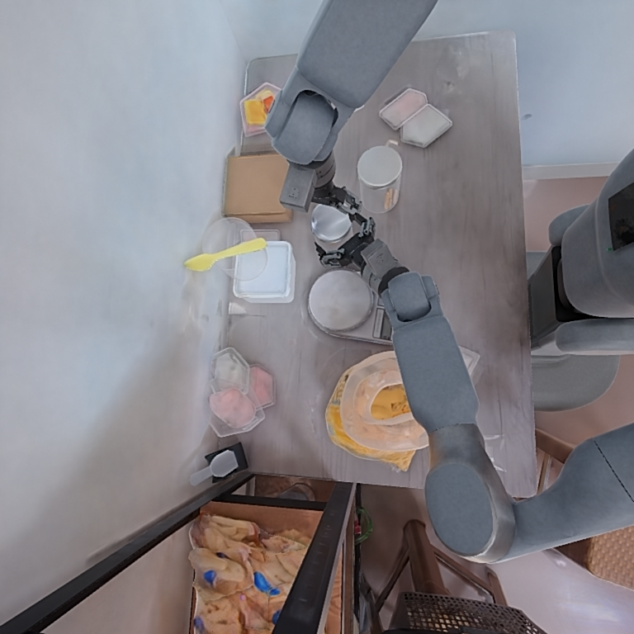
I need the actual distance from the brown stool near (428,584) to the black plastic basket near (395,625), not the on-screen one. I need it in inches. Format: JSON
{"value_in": 13.2}

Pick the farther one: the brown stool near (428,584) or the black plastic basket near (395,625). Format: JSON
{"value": "brown stool"}

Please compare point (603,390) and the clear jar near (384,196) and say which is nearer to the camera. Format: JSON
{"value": "clear jar near (384,196)"}

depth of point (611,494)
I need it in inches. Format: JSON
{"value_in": 14.9}

